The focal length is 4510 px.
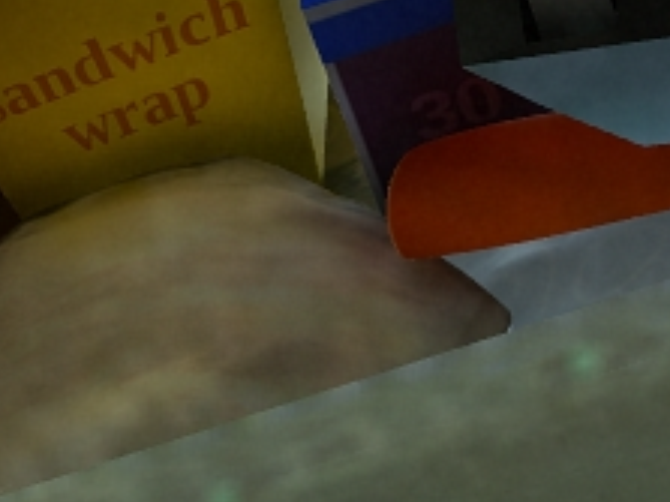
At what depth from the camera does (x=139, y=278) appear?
598 millimetres

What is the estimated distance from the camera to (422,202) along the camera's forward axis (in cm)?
59.8

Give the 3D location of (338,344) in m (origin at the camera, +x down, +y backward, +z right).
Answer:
(0.012, -0.575, 0.000)

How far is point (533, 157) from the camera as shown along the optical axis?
0.59m

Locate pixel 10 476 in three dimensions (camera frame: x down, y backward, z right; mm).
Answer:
(27, -541, -39)

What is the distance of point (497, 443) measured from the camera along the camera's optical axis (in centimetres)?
42.1

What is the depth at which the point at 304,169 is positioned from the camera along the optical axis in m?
0.65

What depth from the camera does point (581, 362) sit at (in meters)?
0.42

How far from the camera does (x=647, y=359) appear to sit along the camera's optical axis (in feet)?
1.37

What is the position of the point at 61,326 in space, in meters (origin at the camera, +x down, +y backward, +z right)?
(0.010, -0.596, -0.036)

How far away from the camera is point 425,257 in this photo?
1.967 feet

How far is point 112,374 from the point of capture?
1.887 feet

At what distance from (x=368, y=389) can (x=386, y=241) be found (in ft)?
0.60
